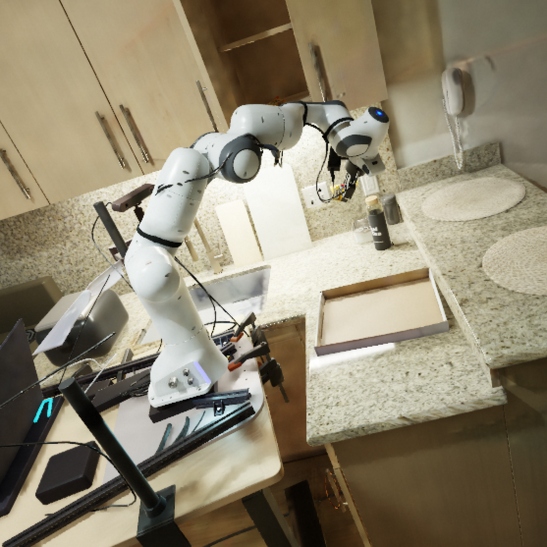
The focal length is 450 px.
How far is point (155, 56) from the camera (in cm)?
152.6
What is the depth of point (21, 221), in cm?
210.7
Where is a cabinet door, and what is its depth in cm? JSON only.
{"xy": [10, 70], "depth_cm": 153.7}
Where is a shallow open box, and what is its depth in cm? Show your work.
Location: (342, 319)
Edges: (317, 324), (439, 299)
Apparent span = sqrt((439 - 317)^2 + (324 - 299)^2) = 125 px
True span ≈ 41.4 cm
Depth = focal length * true span / apparent span = 450 * 41.4 / 125 = 149.0 cm
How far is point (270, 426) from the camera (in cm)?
107.3
